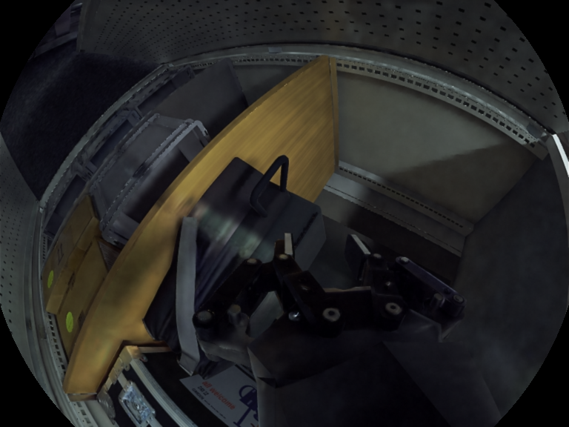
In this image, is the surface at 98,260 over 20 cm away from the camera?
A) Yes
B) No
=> A) Yes
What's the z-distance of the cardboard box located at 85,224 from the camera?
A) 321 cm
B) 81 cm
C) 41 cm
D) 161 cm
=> C) 41 cm
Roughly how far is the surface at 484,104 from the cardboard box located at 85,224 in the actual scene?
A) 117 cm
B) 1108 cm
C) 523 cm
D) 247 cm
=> A) 117 cm
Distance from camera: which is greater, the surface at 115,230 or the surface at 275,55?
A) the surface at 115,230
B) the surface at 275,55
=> B) the surface at 275,55
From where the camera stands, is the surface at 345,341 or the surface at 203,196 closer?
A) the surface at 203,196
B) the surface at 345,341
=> B) the surface at 345,341
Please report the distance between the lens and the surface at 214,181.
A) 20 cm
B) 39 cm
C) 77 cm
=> B) 39 cm
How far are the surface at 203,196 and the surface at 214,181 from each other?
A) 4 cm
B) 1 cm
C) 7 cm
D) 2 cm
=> A) 4 cm
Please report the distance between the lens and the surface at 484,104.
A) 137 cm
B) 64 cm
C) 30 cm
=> C) 30 cm
